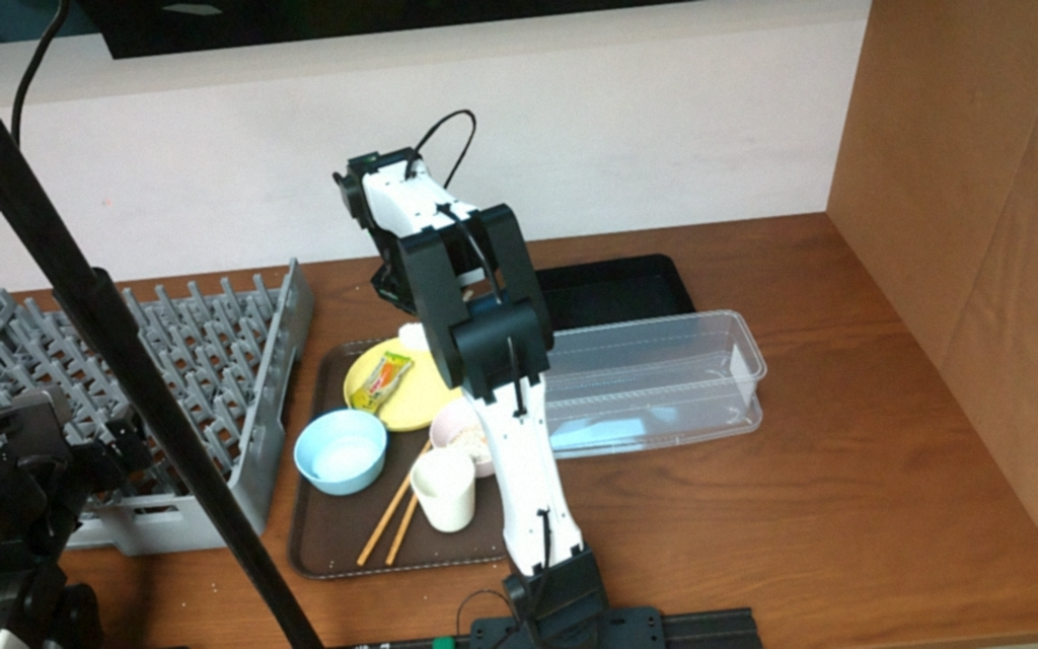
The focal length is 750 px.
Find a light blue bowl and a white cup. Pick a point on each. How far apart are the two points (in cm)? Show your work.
Light blue bowl: at (328, 450), depth ~ 103.3 cm
White cup: at (450, 479), depth ~ 94.7 cm
Gap across the image ~ 17.7 cm
Depth gap = 103.3 - 94.7 = 8.6 cm
Distance = sqrt(gap across the image**2 + depth gap**2) = sqrt(17.7**2 + 8.6**2) = 19.7 cm
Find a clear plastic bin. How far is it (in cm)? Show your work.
Pixel: (621, 383)
Edges: (552, 390), (764, 361)
Span in pixels = sqrt((764 - 552)**2 + (390 - 361)**2) = 214 px
Actual span ~ 29.7 cm
Distance = focal length * actual span / span in pixels = 750 * 29.7 / 214 = 104.1 cm
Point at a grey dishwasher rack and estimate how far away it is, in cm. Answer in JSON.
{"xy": [258, 408], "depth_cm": 98.6}
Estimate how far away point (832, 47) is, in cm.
116.6
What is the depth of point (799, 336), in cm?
113.7
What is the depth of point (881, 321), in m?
1.145
